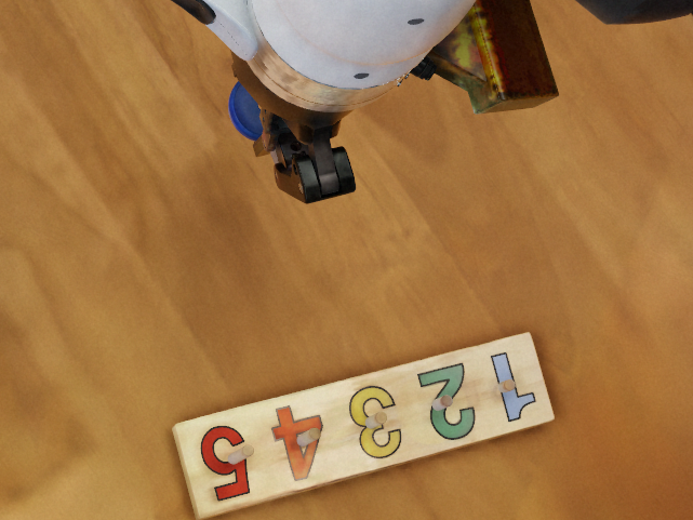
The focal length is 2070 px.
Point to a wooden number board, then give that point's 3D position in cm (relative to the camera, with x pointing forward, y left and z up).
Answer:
(260, 435), at (115.7, 4.8, -9.8)

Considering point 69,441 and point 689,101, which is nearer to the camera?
point 69,441

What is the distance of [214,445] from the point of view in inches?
45.27

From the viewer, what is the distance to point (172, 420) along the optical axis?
1159mm

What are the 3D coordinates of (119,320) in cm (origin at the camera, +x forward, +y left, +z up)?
(116.2, 12.8, -3.4)

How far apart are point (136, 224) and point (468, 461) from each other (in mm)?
235

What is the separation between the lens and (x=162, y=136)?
118.6 cm

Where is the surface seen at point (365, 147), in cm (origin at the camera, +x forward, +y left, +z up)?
(121.3, -1.1, 6.6)

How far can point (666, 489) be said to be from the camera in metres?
1.220

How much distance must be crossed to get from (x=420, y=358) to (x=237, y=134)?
0.550 ft

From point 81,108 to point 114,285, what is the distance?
0.340 feet

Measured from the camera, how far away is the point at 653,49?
1267 mm

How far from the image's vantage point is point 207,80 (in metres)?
1.197

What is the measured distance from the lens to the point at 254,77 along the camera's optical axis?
0.960 m

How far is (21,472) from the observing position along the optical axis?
3.723 ft

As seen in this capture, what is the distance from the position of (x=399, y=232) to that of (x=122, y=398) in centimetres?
19.0

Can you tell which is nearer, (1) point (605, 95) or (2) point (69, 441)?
(2) point (69, 441)
